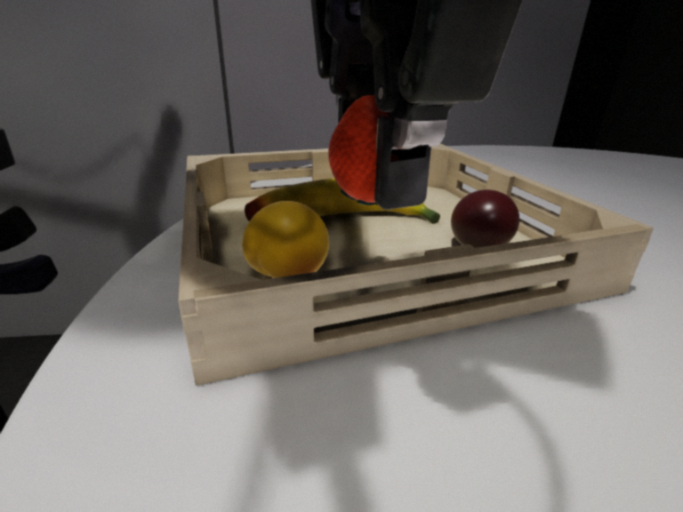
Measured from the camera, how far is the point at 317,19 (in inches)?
7.63

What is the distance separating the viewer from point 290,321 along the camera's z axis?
0.201 m

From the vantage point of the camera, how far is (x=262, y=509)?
14.9cm

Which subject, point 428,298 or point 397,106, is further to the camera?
point 428,298

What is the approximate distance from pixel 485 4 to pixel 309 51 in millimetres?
1042

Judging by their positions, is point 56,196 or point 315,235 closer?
point 315,235

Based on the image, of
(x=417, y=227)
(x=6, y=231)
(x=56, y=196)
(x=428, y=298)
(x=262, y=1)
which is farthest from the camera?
(x=56, y=196)

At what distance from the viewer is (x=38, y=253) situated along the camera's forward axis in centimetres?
119.3

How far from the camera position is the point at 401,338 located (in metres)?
0.233

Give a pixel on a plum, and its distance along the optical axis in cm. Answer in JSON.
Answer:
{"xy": [484, 217], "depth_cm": 30.4}

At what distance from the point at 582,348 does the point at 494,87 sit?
108.5cm

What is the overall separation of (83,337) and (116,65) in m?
1.010

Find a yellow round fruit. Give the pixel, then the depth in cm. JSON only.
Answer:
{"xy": [300, 250], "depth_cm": 25.4}

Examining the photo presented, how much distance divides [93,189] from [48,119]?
7.95 inches

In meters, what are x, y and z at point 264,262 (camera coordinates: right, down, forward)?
(-0.051, 0.004, 0.258)

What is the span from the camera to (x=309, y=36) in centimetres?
101.2

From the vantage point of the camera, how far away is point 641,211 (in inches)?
17.51

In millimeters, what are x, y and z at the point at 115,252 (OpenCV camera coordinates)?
(-704, -12, 1221)

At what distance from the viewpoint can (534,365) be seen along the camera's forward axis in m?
0.220
